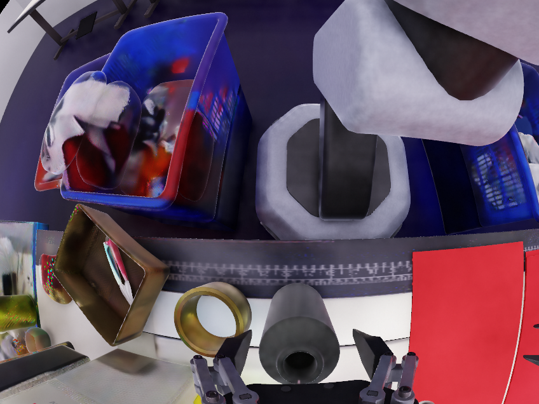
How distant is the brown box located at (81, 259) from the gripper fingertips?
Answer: 32.8 centimeters
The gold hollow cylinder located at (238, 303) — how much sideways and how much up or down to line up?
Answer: 6.3 centimeters left, then 1.0 centimeters up
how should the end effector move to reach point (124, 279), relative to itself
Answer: 23.0 centimeters left, then 1.4 centimeters up, then 7.1 centimeters forward
